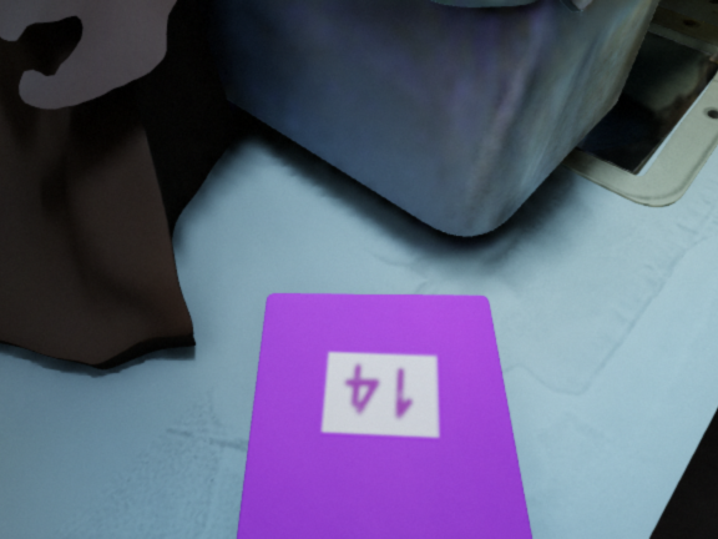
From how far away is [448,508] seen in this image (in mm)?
91

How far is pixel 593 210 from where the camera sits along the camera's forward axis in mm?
189

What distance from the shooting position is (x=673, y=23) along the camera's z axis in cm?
25.3

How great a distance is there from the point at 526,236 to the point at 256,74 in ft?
0.384

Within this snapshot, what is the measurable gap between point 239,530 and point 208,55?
0.162 m

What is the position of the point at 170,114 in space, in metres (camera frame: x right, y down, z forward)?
(-0.065, -0.053, 0.176)

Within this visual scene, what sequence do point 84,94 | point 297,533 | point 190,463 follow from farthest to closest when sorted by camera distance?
1. point 190,463
2. point 84,94
3. point 297,533

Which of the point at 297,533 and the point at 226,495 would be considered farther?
the point at 226,495

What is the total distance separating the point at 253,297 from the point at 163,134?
6.4 centimetres

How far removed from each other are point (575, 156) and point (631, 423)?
0.353 ft

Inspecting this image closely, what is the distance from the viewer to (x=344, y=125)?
6.81 inches

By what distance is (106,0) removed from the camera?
12.5 centimetres

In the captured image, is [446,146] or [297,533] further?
[446,146]

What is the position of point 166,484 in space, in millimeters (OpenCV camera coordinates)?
(-53, 59, 141)

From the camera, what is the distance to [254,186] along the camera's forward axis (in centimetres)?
20.4

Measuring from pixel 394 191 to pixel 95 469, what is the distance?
0.410 ft

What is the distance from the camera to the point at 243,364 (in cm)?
16.1

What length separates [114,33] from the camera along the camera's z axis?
4.90 inches

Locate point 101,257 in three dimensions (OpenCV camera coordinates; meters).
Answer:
(-0.073, -0.003, 0.146)

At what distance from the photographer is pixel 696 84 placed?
257 millimetres

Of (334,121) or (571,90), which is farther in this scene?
(334,121)

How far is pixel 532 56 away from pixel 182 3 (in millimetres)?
119

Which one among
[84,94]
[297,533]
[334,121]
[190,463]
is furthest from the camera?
[334,121]
